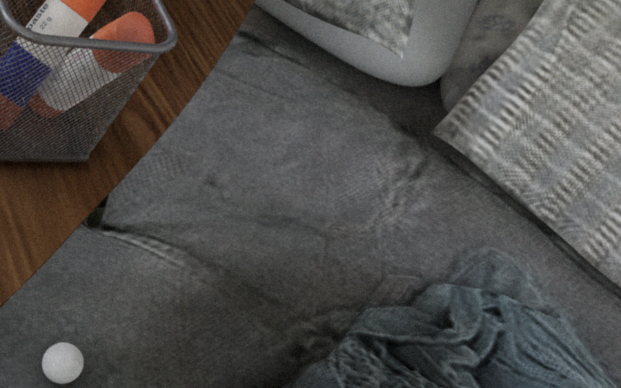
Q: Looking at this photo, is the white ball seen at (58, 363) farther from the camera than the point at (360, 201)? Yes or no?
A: No.
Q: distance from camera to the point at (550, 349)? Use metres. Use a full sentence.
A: The scene depth at the point at (550, 349) is 1.41 m.
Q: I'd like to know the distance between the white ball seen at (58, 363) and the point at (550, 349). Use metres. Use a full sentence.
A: A string stretched from the white ball seen at (58, 363) to the point at (550, 349) would measure 0.63 m.
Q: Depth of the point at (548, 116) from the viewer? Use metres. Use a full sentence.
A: Along the camera's viewing axis, the point at (548, 116) is 1.58 m out.
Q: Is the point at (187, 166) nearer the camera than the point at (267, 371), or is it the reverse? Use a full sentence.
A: For the point at (187, 166) versus the point at (267, 371), closer to the camera is the point at (267, 371).
